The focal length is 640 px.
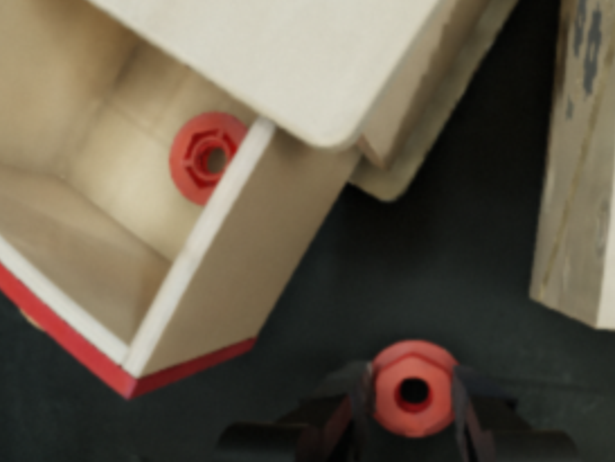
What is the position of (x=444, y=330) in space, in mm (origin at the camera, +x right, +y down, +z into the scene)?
(49, 37, 229)

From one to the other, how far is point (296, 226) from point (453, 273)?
0.213 feet

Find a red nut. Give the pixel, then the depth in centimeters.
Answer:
(404, 418), 20.5 centimeters

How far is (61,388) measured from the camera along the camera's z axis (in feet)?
0.866

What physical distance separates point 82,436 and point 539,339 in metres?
0.194

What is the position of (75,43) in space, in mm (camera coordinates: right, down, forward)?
(-89, -65, 221)

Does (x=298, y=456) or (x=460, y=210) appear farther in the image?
(x=460, y=210)

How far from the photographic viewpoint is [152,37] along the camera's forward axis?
141 mm

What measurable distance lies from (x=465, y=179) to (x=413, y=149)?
0.075 feet

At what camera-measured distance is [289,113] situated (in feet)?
0.431

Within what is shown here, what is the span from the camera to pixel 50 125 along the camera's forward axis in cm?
23.5

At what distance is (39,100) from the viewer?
0.727ft

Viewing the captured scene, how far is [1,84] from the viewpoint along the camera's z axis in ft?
0.656

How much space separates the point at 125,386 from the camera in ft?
0.499

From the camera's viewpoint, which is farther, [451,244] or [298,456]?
[451,244]

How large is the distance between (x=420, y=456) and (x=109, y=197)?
15.7 cm

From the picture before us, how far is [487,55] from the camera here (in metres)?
0.231
